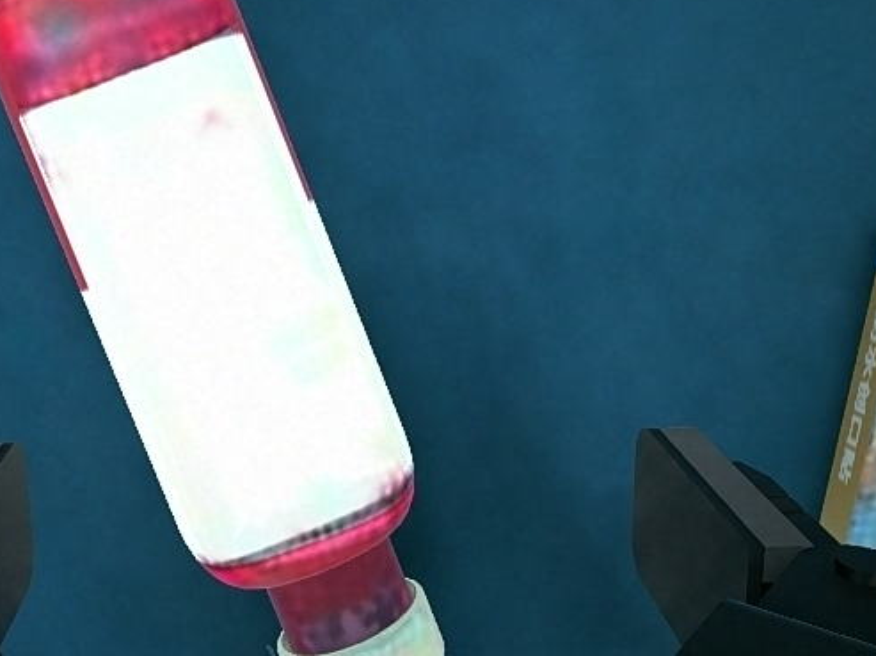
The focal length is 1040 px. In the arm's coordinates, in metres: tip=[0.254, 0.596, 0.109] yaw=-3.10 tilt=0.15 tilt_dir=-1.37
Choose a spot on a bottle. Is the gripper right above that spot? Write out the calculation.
Bottle: pixel (169, 240)
Going straight down, the gripper lands at: (331, 384)
Offset right in the picture ≈ -0.035 m
Offset up in the picture ≈ 0.033 m
Picture right, in the arm's axes = (cos(yaw), sin(yaw)) = (cos(-3.10), sin(-3.10)) = (-0.999, -0.042)
Picture up, in the arm's axes = (-sin(yaw), cos(yaw)) = (0.042, -0.999)
Move = offset right * picture right + offset up * picture up = -0.035 * (-0.999, -0.042) + 0.033 * (0.042, -0.999) = (0.036, -0.031) m
Target = tip + move = (0.254, 0.596) + (0.036, -0.031) = (0.290, 0.565) m
Distance to move = sqrt(0.036^2 + (-0.031)^2) = 0.048 m
Lined up (within 0.02 m)? 0.048 >= 0.02, so no
